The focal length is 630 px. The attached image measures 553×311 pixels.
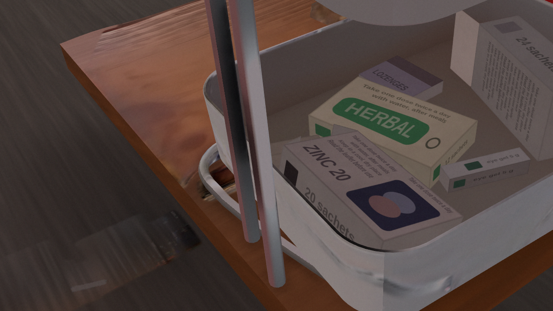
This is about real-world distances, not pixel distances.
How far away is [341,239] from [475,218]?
10.1 centimetres

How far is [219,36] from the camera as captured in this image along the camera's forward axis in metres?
0.48

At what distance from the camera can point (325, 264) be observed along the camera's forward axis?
1.720ft

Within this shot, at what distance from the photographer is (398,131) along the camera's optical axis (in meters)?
0.64

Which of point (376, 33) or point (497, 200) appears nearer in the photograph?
point (497, 200)

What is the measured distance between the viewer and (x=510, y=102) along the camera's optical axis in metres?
0.66

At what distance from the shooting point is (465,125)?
64.2cm

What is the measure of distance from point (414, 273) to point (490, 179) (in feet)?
0.61

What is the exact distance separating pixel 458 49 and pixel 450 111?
11.8 centimetres

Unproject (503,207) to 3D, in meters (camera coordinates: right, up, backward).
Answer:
(0.173, -0.039, -0.484)

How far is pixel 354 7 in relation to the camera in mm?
345

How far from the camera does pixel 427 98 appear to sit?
0.73 metres

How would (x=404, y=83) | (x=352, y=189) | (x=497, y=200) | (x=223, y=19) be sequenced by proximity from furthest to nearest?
1. (x=404, y=83)
2. (x=497, y=200)
3. (x=352, y=189)
4. (x=223, y=19)

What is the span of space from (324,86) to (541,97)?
249 mm

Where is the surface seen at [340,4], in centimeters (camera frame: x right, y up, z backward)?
(3.6, 8.3, -35.1)

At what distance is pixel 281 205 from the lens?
1.837 feet

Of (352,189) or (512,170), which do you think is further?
(512,170)

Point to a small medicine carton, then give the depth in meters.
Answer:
(501, 161), 0.611 meters
